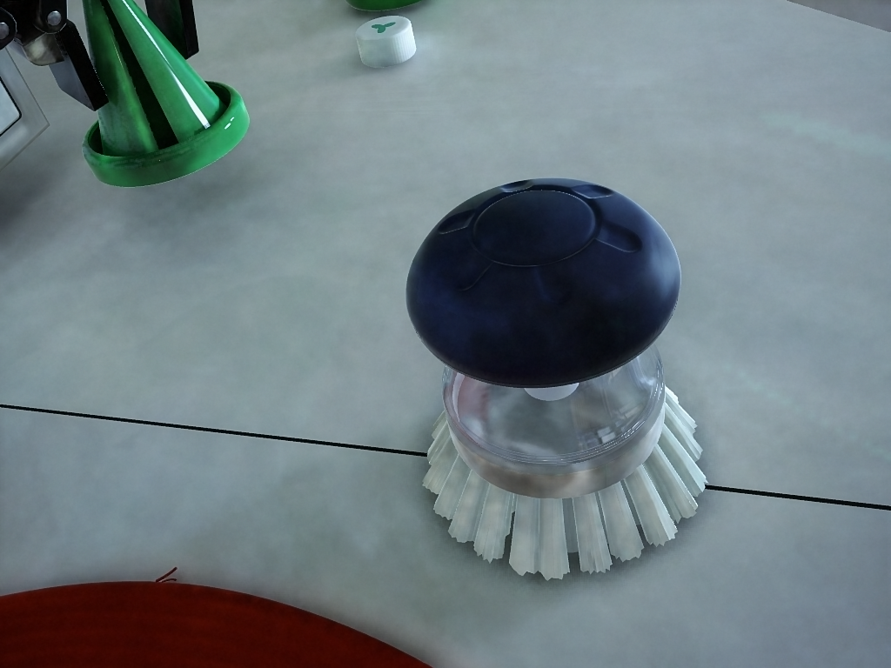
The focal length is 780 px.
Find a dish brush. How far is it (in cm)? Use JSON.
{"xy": [587, 290], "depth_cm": 14.8}
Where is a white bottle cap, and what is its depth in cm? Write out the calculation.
Pixel: (390, 50)
Opposite edges: (358, 48), (413, 35)
Apparent size = √((413 − 358)² + (48 − 35)²) = 57 px
True size ≈ 3.0 cm
Distance = focal length × true size / apparent size = 780 × 3.0 / 57 = 41.1 cm
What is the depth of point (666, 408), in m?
0.194
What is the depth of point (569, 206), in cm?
16.1
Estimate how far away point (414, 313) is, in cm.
16.3
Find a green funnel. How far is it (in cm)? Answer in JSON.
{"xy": [167, 137], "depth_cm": 31.5}
